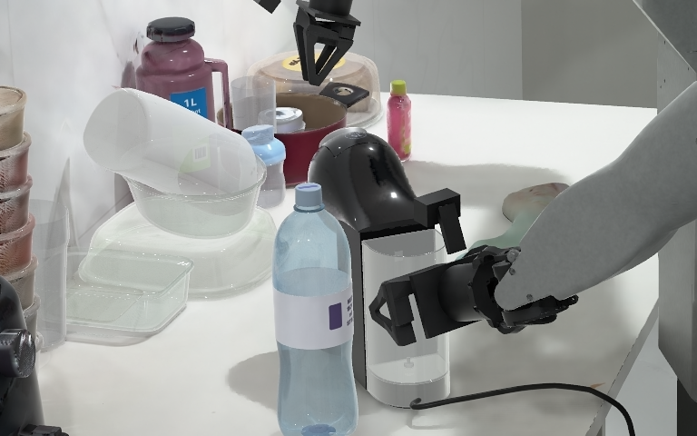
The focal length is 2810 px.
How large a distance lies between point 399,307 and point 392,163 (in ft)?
1.292

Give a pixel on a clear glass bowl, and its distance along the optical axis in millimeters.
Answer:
(215, 213), 3422 millimeters

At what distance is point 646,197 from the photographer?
2567mm

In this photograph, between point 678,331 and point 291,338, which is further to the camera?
point 678,331

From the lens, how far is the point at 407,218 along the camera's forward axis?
3.102 m

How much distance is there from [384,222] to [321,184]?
110 millimetres

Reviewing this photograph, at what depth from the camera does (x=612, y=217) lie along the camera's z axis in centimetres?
259.3

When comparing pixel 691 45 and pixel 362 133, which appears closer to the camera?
pixel 691 45

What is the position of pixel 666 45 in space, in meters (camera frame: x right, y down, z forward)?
(0.355, -0.192, 3.134)

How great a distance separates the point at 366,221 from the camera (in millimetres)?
3096

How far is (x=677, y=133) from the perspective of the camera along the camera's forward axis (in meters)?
2.533

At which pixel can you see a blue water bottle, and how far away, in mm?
[315, 239], 2933 mm

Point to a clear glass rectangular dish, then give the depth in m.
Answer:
(92,265), 3.452 m

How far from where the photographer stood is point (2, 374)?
2649 millimetres

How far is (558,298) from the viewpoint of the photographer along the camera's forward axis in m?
2.644

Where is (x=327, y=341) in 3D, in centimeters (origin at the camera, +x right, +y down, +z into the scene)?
(-2.3, 13.1, 296.6)

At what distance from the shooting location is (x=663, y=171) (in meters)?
2.546

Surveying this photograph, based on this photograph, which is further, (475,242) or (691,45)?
(475,242)

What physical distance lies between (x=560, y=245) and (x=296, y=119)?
1.284 metres

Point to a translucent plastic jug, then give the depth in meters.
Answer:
(134, 134), 3.376 meters

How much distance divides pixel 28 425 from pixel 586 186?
22.87 inches
